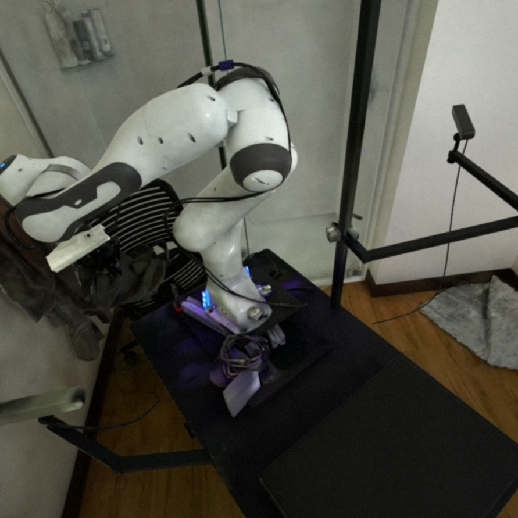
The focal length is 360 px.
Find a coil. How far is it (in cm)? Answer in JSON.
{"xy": [231, 340], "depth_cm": 102.2}
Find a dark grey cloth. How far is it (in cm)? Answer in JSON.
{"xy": [141, 282], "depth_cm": 96.9}
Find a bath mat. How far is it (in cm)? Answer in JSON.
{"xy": [474, 310], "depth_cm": 202.6}
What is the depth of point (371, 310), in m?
2.092
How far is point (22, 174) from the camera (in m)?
0.676
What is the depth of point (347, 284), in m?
2.255
